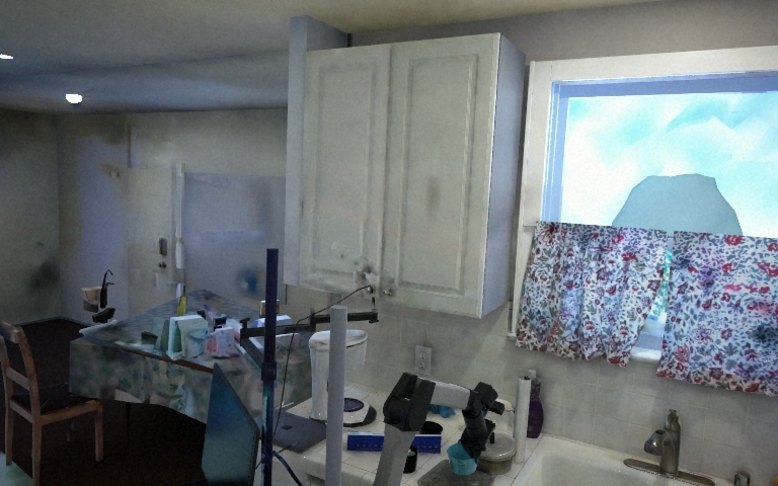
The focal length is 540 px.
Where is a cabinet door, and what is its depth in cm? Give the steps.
Pixel: (334, 87)
Endpoints: (338, 293), (349, 47)
Size in the image = sqrt((349 - 338)^2 + (293 - 47)^2) = 246 px
Real size: about 90.6 cm
Distance = focal length * real size / size in the image = 540 * 90.6 / 246 = 198.9 cm
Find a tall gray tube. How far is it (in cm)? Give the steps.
Pixel: (523, 393)
Endpoints: (517, 461), (524, 375)
Size in the image = sqrt((524 - 517)^2 + (461 - 375)^2) = 86 px
Real size: about 28.4 cm
Distance = focal length * real size / size in the image = 540 * 28.4 / 86 = 178.3 cm
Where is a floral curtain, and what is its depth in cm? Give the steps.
Pixel: (591, 272)
Endpoints: (582, 359), (602, 225)
Size in the image = sqrt((602 - 582)^2 + (359 - 225)^2) = 135 px
Real size: about 47.1 cm
Distance = focal length * real size / size in the image = 540 * 47.1 / 135 = 188.4 cm
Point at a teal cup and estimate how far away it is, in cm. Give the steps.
Pixel: (455, 457)
Endpoints: (449, 446), (470, 473)
Size in the image = sqrt((470 - 449)^2 + (473 - 446)^2) = 34 px
Real size: about 10.1 cm
Distance = focal length * real size / size in the image = 540 * 10.1 / 34 = 160.4 cm
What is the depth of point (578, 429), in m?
1.970
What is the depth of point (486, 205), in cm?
175.5
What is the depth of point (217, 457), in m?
1.239
